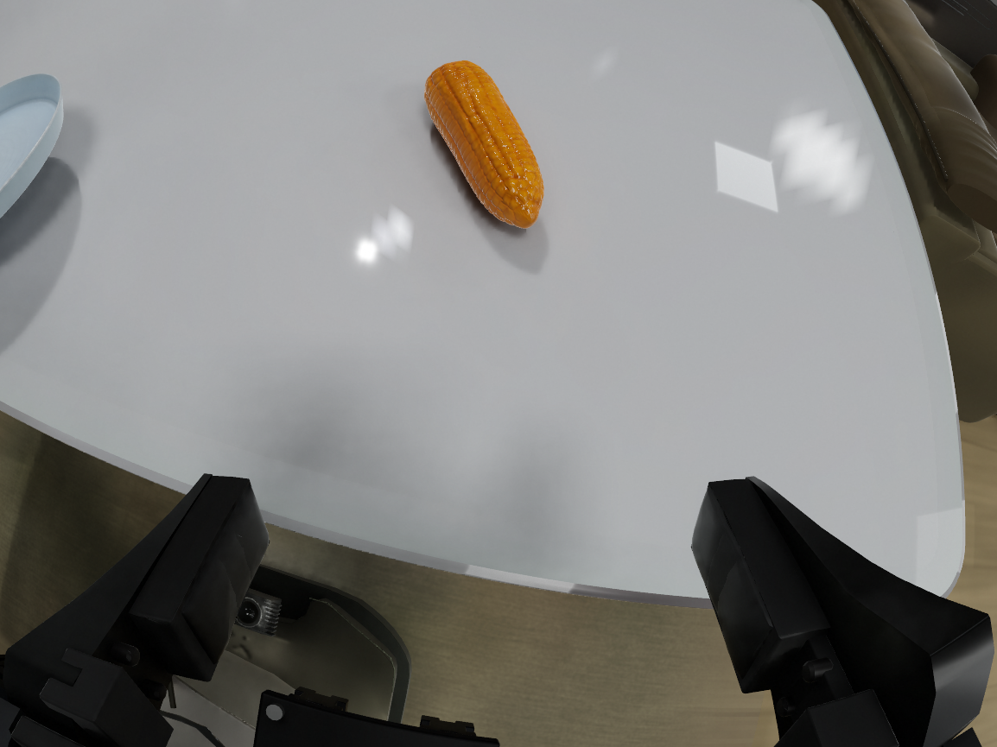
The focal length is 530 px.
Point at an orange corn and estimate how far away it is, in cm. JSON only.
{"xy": [511, 164], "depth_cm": 27.5}
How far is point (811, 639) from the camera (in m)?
0.067
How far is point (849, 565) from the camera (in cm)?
7.0
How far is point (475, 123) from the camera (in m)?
0.282
